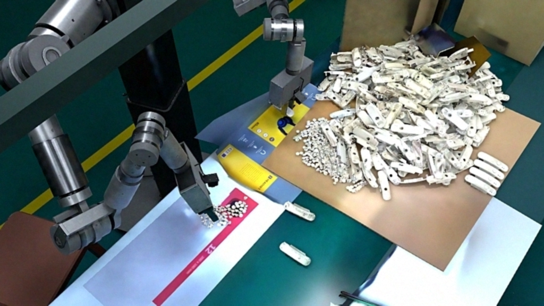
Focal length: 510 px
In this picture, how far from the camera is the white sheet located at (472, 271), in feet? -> Roughly 4.3 ft.
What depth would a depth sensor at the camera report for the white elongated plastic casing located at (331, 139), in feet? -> 5.0 ft.
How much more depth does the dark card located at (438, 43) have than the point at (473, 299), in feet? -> Around 1.2 ft deeper.
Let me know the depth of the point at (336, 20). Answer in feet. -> The camera is 9.8 ft from the point at (336, 20).
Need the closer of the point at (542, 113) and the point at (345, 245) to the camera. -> The nearer one is the point at (345, 245).
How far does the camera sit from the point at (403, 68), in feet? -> Estimated at 5.2 ft.
